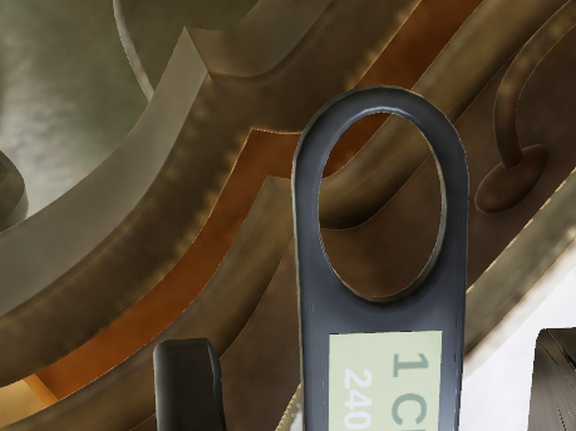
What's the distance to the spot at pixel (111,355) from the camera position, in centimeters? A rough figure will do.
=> It's about 43cm away.
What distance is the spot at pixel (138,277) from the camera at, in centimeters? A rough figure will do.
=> Close to 34cm.
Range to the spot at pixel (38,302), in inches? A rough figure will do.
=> Depth: 13in.
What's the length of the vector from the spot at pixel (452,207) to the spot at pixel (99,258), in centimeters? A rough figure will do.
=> 19cm
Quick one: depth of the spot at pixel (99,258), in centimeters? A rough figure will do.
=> Close to 34cm.
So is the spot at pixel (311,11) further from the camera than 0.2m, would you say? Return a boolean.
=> True
